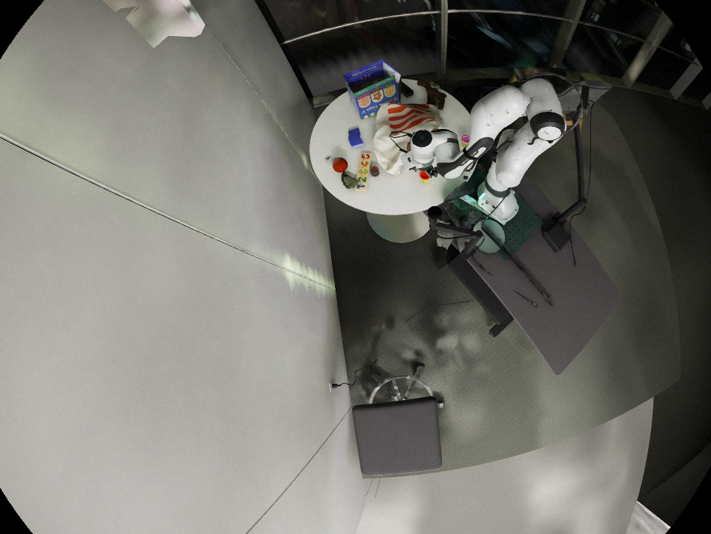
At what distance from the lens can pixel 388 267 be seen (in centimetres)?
232.5

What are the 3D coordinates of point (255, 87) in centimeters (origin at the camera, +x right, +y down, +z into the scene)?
(-56.6, -103.0, 131.8)

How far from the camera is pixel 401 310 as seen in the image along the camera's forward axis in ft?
7.34

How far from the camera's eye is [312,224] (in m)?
2.05

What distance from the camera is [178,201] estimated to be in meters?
0.70

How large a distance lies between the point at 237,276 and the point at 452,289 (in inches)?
68.26

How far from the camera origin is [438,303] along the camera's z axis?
219.0 cm

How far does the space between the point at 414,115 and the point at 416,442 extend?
167.3 centimetres

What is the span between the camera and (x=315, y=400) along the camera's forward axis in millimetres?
1434

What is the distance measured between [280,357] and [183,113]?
3.425 ft

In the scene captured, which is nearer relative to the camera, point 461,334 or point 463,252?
point 463,252

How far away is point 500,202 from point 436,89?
0.81m

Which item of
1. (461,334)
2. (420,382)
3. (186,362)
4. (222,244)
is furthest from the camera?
(461,334)

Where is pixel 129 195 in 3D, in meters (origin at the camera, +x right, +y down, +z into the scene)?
(-0.542, -0.176, 0.510)

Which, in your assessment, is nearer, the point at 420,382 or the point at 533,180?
the point at 420,382

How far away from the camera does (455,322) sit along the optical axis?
2135mm

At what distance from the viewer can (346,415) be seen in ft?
6.42
